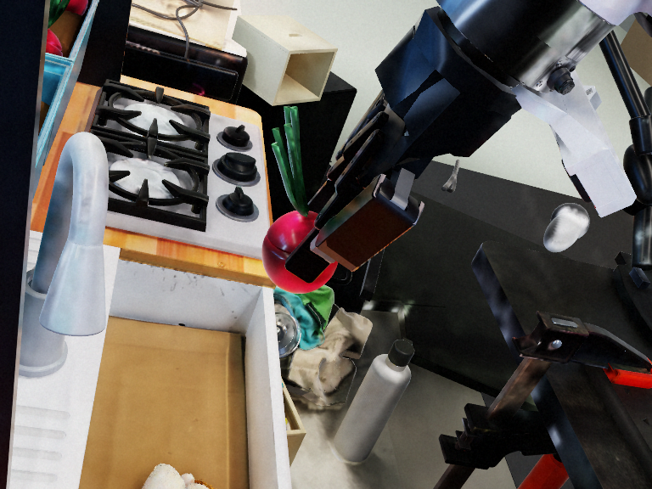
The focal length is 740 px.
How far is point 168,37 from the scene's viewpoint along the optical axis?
129.1cm

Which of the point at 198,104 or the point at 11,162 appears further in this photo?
the point at 198,104

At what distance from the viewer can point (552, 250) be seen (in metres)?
1.31

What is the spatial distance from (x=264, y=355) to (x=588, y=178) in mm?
405

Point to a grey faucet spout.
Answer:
(70, 286)

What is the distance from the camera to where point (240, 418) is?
2.362 ft

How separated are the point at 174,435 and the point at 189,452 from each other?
23 millimetres

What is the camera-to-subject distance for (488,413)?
51.4 centimetres

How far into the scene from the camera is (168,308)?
30.47 inches

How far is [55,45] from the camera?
668mm

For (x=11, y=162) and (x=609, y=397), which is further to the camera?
(x=609, y=397)

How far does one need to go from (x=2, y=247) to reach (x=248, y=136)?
65.0 cm

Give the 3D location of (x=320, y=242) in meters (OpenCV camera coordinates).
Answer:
(-0.003, -0.001, 0.419)

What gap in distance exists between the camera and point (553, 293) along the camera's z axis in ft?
1.94

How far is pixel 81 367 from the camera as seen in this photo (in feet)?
1.92

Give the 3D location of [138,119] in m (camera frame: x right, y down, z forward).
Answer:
(-0.226, -0.151, 0.895)

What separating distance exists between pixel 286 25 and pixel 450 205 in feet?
3.50

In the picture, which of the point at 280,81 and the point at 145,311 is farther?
the point at 280,81

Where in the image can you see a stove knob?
(245, 168)

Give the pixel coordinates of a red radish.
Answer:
(283, 227)
